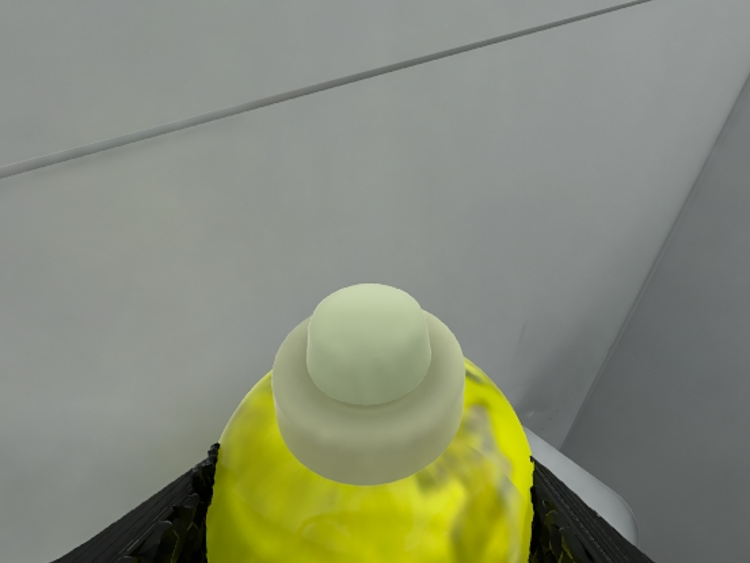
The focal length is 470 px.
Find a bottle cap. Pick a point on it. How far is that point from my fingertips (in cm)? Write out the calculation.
Where the fingertips would meet: pixel (377, 472), depth ≈ 9.4 cm
Bottle cap: pixel (383, 353), depth ≈ 5.9 cm
Ahead = object depth − fingertip depth = 5.9 − 9.4 = -3.5 cm
Right of the fingertips ≈ 0.3 cm
Down from the fingertips ≈ -3.0 cm
Distance = √(ahead² + right² + down²) = √((-3.5)² + 0.3² + (-3.0)²) = 4.6 cm
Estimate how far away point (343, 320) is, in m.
0.063
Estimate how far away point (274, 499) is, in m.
0.066
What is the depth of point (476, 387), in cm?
8.3
